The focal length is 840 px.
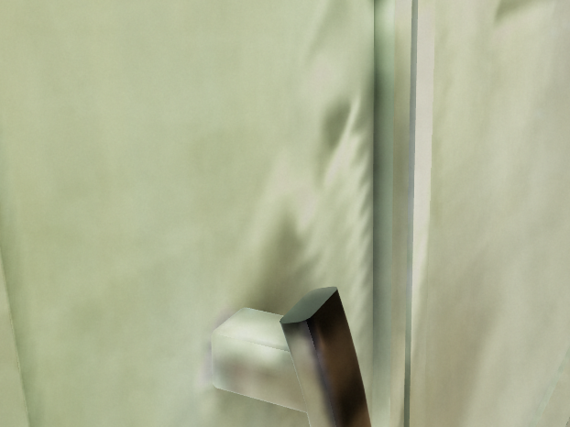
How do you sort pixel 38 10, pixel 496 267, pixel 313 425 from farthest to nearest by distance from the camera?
pixel 496 267
pixel 313 425
pixel 38 10

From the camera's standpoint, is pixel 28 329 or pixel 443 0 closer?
pixel 28 329

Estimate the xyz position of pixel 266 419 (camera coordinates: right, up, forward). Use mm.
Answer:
(-4, -43, 176)

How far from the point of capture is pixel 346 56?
18.6cm

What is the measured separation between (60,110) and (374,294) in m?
0.127

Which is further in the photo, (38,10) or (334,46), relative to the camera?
(334,46)

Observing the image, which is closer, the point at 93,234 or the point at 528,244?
the point at 93,234

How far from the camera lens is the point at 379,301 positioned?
0.221m

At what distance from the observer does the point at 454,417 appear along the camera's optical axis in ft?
0.992

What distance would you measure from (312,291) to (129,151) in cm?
4.3

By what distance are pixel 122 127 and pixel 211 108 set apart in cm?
2.3

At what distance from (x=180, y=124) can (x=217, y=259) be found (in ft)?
0.091

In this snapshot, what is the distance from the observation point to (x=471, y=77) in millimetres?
263

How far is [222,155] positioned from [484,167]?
0.543 feet

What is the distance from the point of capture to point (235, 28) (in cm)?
14.5

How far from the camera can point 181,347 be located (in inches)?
5.66

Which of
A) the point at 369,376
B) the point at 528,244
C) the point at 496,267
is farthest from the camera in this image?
the point at 528,244

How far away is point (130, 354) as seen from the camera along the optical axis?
0.430ft

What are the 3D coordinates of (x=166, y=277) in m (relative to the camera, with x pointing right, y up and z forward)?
(-0.019, -0.010, 0.137)

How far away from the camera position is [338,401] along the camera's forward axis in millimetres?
142

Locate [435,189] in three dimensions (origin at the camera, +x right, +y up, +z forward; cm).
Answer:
(4.4, 0.7, 24.6)

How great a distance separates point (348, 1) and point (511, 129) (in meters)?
0.153

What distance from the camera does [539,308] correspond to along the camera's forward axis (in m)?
0.413
